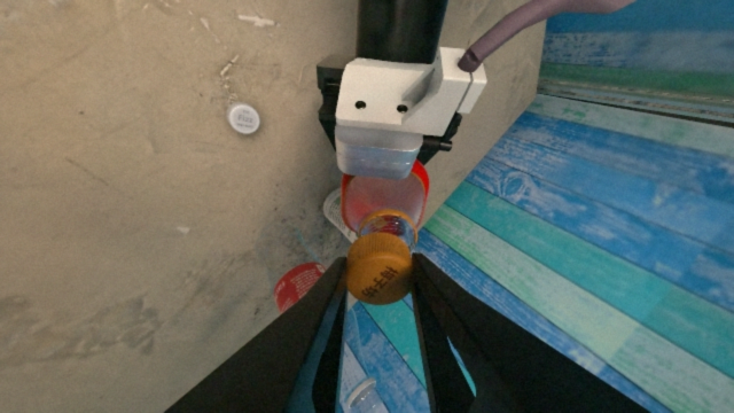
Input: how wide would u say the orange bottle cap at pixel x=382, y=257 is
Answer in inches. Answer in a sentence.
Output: The breadth of the orange bottle cap at pixel x=382, y=257 is about 1.1 inches.
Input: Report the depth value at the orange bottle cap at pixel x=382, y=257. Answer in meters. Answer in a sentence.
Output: The camera sees the orange bottle cap at pixel x=382, y=257 at a depth of 0.085 meters.
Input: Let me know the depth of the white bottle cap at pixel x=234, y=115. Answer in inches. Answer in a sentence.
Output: The white bottle cap at pixel x=234, y=115 lies at roughly 9.0 inches from the camera.
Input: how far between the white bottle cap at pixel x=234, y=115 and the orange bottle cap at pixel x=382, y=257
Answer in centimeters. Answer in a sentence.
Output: The distance of the white bottle cap at pixel x=234, y=115 from the orange bottle cap at pixel x=382, y=257 is about 23.1 centimeters.
